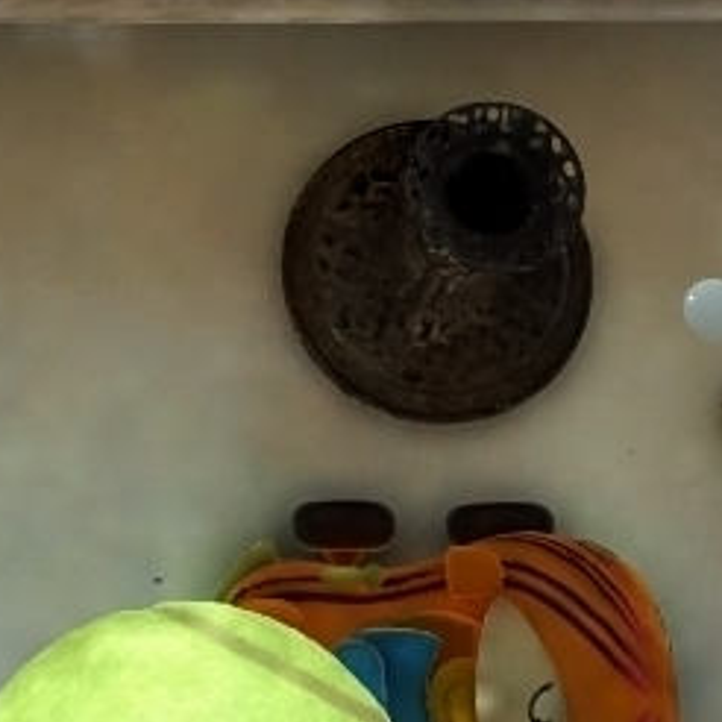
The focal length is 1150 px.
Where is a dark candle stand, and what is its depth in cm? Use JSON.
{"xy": [418, 262], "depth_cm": 31.9}
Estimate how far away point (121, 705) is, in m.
0.133
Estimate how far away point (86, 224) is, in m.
0.360
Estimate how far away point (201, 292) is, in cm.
35.4
